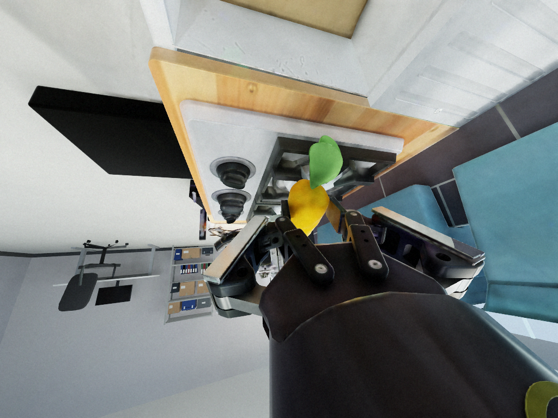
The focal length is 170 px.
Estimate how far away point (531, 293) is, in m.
0.110
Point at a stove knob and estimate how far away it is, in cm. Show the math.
Pixel: (226, 202)
Endpoints: (218, 203), (244, 203)
Size in pixels = 244 - 218 = 26 px
Physical size ≈ 3.9 cm
Depth = focal length * physical size / size in pixels = 170 * 3.9 / 26 = 25.5 cm
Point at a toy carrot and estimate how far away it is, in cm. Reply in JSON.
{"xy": [321, 155], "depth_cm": 12.2}
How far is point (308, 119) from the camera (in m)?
0.147
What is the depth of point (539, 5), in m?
0.090
